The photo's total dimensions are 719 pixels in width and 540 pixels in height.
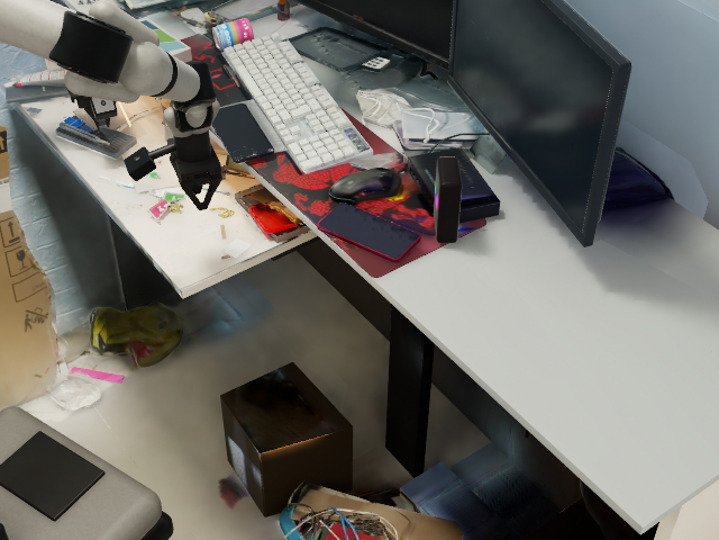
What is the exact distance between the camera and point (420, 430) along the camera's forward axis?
7.949 ft

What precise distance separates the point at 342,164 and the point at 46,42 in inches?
26.35

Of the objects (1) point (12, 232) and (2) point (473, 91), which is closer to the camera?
(2) point (473, 91)

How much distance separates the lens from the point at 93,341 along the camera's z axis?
2.770 meters

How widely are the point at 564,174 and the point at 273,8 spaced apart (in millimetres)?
900

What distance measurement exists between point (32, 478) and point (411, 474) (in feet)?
2.811

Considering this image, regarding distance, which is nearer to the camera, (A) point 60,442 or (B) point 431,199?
(B) point 431,199

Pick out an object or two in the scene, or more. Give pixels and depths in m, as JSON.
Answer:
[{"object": "white keyboard", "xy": [300, 105], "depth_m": 1.967}, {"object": "dark rectangular tray", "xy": [321, 39], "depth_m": 2.173}, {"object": "yellow bag", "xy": [139, 335], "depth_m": 2.771}, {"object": "black mouse", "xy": [387, 181], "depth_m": 1.780}, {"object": "phone", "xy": [399, 243], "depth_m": 1.691}]

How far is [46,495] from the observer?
2233 mm

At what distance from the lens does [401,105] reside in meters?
1.984

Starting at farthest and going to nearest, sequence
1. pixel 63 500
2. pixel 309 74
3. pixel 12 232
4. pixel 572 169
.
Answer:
pixel 12 232
pixel 63 500
pixel 309 74
pixel 572 169

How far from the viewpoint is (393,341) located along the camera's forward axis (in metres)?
2.335

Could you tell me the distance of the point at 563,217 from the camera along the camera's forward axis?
5.340ft

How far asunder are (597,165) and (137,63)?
634 millimetres

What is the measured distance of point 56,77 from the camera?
2.264 meters

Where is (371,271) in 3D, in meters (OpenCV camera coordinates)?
(0.018, 0.003, 1.653)

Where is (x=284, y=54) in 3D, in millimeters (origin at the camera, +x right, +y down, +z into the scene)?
(-145, -417, 2095)

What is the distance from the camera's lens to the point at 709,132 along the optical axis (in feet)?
5.476
